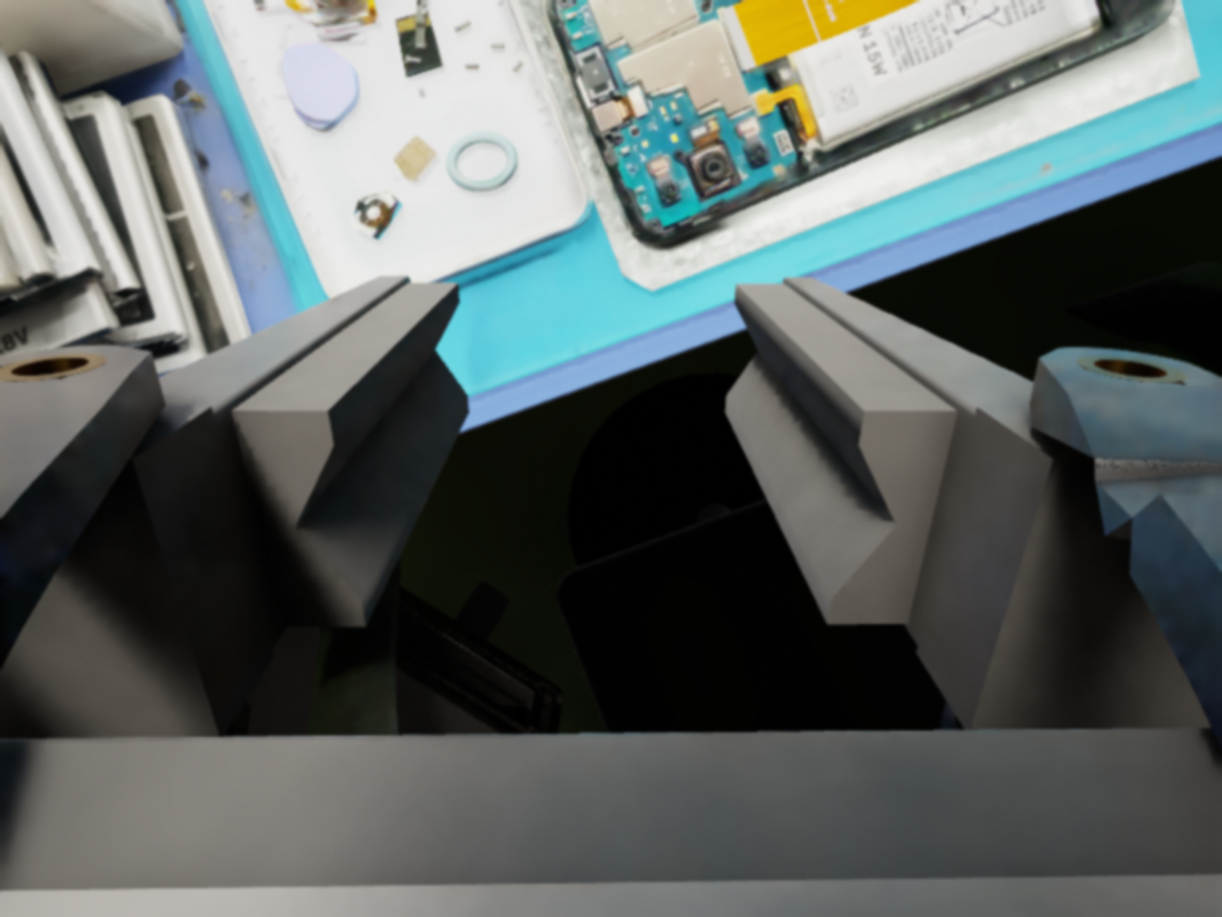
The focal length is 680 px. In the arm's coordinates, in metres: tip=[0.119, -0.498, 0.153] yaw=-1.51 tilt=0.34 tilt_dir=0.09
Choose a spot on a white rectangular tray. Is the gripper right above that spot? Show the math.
White rectangular tray: at (525, 102)
Spot straight below the gripper: (601, 371)
Error right in the image ≈ -0.022 m
Error up in the image ≈ 0.074 m
Image right, in the arm's axes = (cos(yaw), sin(yaw)) = (cos(-1.51), sin(-1.51)) = (0.061, -0.998)
Image up, in the arm's axes = (-sin(yaw), cos(yaw)) = (0.998, 0.061)
Move = error right · image right + error up · image up = -0.022 · (0.061, -0.998) + 0.074 · (0.998, 0.061) = (0.073, 0.026) m
Goal = tip + move = (0.119, -0.498) + (0.073, 0.026) = (0.192, -0.472) m
Length of the move = √(0.073² + 0.026²) = 0.077 m
Lined up (within 0.02 m)? 0.077 ≥ 0.02, so no
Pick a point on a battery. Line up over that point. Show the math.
Battery: at (120, 164)
Spot straight below the gripper: (601, 371)
Error right in the image ≈ -0.122 m
Error up in the image ≈ 0.052 m
Image right, in the arm's axes = (cos(yaw), sin(yaw)) = (cos(-1.51), sin(-1.51)) = (0.061, -0.998)
Image up, in the arm's axes = (-sin(yaw), cos(yaw)) = (0.998, 0.061)
Move = error right · image right + error up · image up = -0.122 · (0.061, -0.998) + 0.052 · (0.998, 0.061) = (0.044, 0.125) m
Goal = tip + move = (0.119, -0.498) + (0.044, 0.125) = (0.163, -0.373) m
Length of the move = √(0.044² + 0.125²) = 0.133 m
Lined up before the move (within 0.02 m)? 0.133 ≥ 0.02, so no
